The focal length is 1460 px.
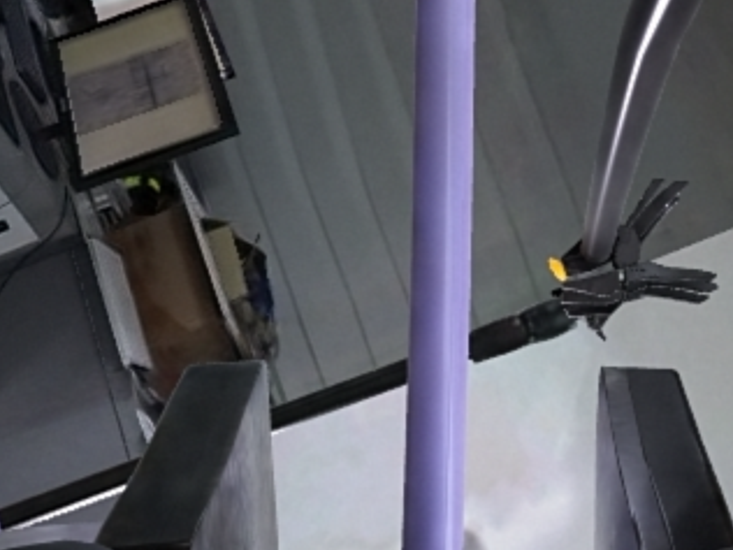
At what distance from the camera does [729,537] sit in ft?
0.316

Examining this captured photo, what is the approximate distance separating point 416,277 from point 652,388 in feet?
0.187

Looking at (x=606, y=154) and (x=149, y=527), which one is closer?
(x=149, y=527)

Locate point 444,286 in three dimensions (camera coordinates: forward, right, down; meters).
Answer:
(0.173, 0.009, 0.001)

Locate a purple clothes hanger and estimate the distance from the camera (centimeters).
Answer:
[441,142], 17.5 centimeters

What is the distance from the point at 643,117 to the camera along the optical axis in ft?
2.027

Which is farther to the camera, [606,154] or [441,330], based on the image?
[606,154]

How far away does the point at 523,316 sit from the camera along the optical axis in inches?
50.41

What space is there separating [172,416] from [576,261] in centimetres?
91.5

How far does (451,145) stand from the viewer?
0.176m

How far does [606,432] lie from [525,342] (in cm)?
117.1

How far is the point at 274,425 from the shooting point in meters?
1.283

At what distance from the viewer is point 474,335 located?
1.283 metres

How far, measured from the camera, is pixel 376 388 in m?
1.282

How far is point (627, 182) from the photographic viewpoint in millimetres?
763

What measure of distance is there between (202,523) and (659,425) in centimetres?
3.7

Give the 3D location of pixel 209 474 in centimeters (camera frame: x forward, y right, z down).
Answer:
(10.7, -1.1, 1.5)
